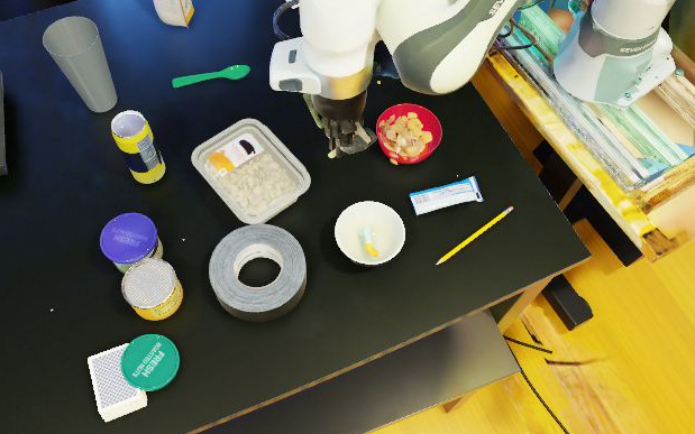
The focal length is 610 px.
From the card deck seen at [103, 375] to the red bowl seen at [430, 120] it is 71.3 centimeters.
Looking through the camera, the red bowl seen at [430, 120] is about 114.7 centimeters away.
The photo places the card deck seen at [103, 375] at a depth of 91.2 centimeters.
The depth of the drink can seen at [139, 149] is 99.4 centimeters.
